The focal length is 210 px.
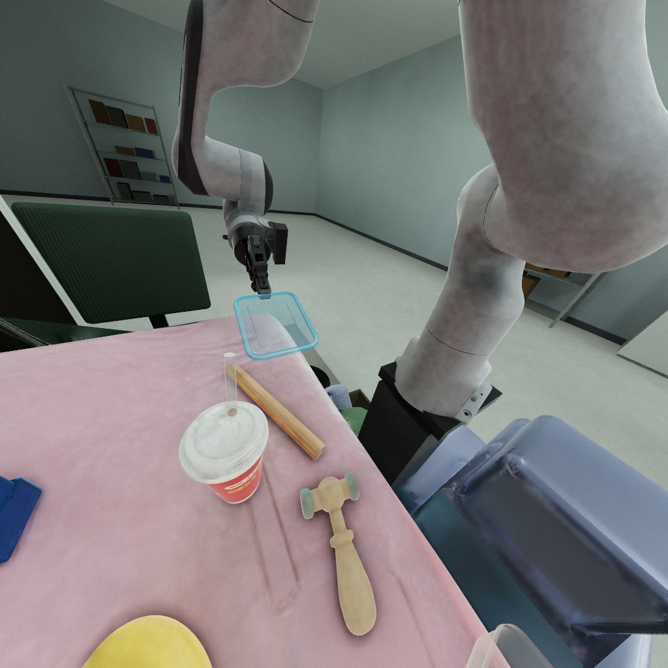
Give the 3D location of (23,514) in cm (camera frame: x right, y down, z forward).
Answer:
(-33.4, 19.4, 22.8)

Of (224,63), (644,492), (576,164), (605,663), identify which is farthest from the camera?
(605,663)

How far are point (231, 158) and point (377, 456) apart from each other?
73.2 cm

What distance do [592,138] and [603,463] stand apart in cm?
47.7

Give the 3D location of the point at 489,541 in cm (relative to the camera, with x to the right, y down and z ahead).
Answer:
(28.5, 37.9, 38.7)

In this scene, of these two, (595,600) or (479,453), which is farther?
(479,453)

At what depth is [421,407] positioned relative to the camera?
1.289 ft

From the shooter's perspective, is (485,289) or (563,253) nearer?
(563,253)

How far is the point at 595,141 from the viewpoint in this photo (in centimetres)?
16.0

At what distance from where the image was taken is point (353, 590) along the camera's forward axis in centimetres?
20.4

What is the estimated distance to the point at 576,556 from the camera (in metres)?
0.29

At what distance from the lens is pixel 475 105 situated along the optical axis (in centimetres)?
20.9

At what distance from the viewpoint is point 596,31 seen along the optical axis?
0.15 meters

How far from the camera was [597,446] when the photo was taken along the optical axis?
1.227 ft

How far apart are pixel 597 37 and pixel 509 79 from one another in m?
0.05

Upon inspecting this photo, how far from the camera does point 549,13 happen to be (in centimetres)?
15.0

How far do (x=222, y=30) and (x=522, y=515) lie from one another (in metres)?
0.78
